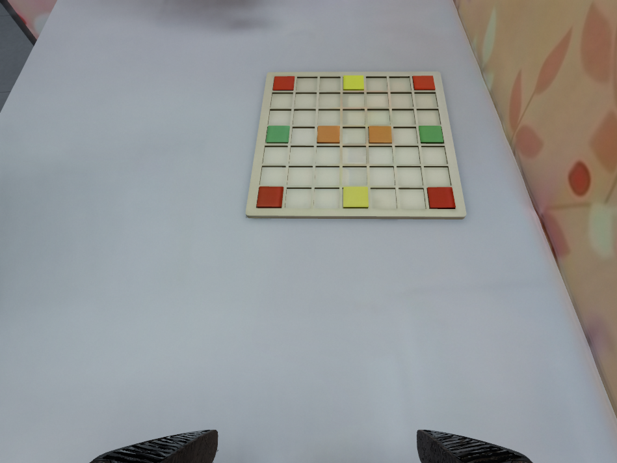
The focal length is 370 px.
Between the green tile at (279, 131) and the yellow tile at (360, 198), the closer to the fingers is the yellow tile.
Relative to the end effector, the red tile at (434, 195) falls on the right.
According to the wrist camera, the cream grid board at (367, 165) sits relative to the claw's center line at 0.200 meters up.
In the plane at right angles to the fingers, the tool must move to align with point (380, 320) by 0.049 meters right and 0.042 meters up.
Relative to the jaws, the side-to-side position of the cream grid board is 0.045 meters right.
To center point (377, 277) on the tool axis, the gripper moves 0.048 meters right and 0.080 meters up.
